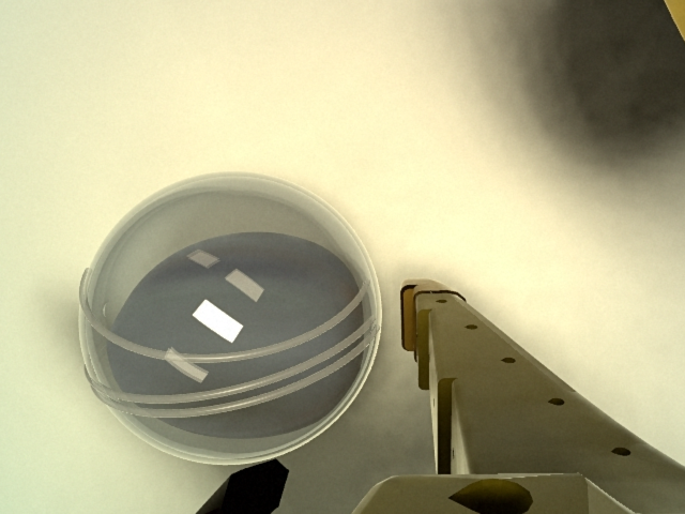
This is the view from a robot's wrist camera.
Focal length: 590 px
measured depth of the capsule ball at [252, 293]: 8.1 centimeters.
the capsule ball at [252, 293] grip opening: 4.5 centimeters.
